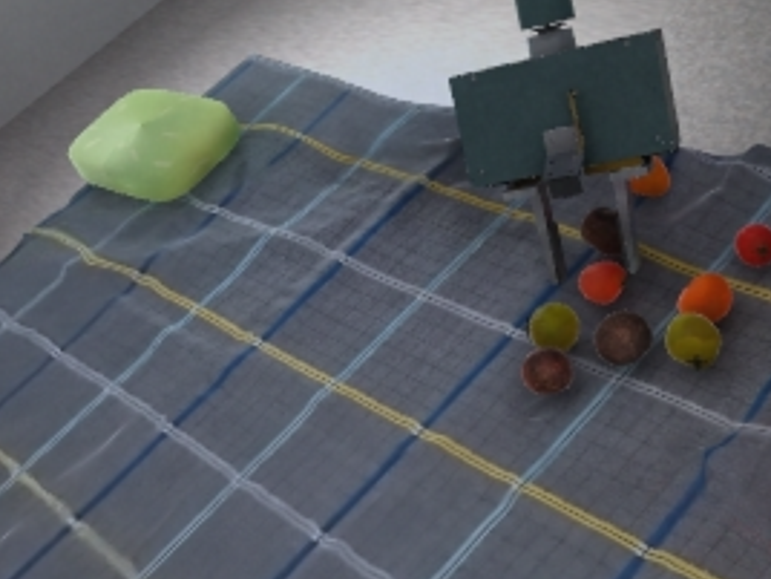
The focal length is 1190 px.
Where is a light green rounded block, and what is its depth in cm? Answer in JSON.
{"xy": [136, 131], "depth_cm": 130.8}
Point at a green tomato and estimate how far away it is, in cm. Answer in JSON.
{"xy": [562, 321], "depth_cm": 87.6}
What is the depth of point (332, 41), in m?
2.75
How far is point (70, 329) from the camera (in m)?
1.18
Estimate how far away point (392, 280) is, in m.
1.04
